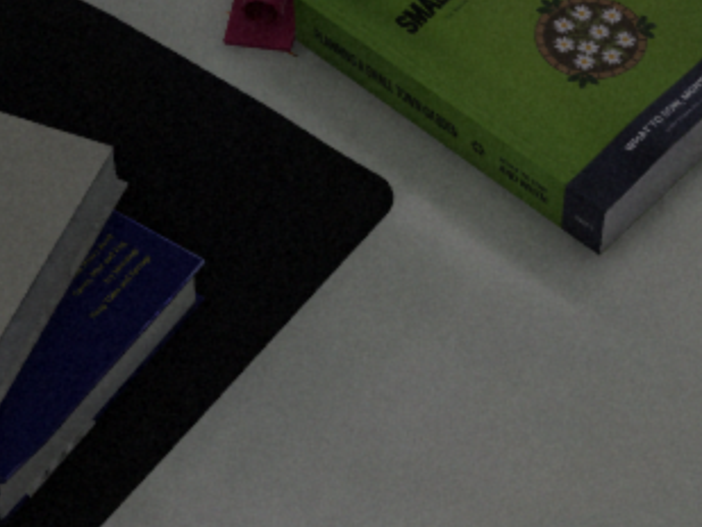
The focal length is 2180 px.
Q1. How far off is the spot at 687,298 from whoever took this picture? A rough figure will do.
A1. 1.3 m

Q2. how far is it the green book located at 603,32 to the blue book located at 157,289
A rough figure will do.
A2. 0.3 m

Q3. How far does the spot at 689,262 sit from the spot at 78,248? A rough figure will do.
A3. 0.4 m

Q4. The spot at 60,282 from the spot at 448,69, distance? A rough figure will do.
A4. 0.3 m

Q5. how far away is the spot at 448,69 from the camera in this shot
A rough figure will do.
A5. 1.3 m

